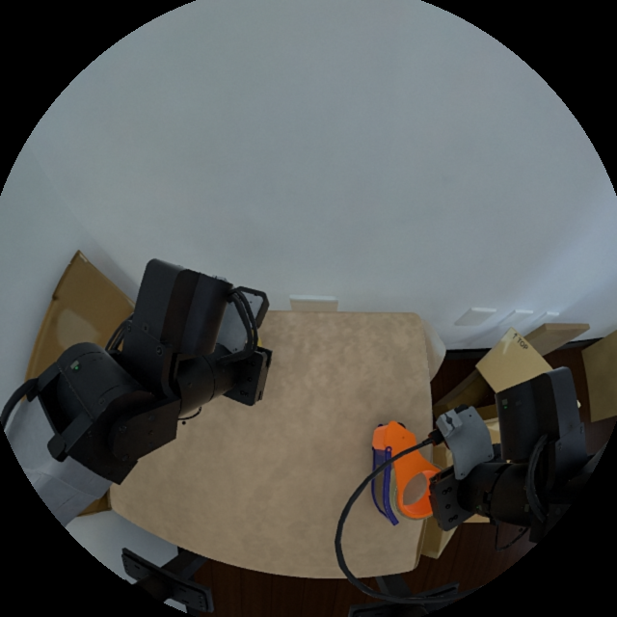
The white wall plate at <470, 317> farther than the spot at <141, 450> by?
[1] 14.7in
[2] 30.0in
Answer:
1
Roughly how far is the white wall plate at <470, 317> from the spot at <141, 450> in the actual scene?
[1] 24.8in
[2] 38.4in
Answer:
1
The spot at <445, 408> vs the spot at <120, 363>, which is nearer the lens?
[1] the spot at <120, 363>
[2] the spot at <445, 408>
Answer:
1
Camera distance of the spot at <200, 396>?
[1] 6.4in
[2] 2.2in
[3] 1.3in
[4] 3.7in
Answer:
1
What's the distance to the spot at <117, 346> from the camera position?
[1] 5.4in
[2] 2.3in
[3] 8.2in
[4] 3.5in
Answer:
1
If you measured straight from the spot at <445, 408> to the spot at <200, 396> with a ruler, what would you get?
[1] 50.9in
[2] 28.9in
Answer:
2
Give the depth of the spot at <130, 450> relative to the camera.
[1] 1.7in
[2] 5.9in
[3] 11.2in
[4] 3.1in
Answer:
4
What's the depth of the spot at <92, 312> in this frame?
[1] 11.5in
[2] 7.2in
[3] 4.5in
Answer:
1
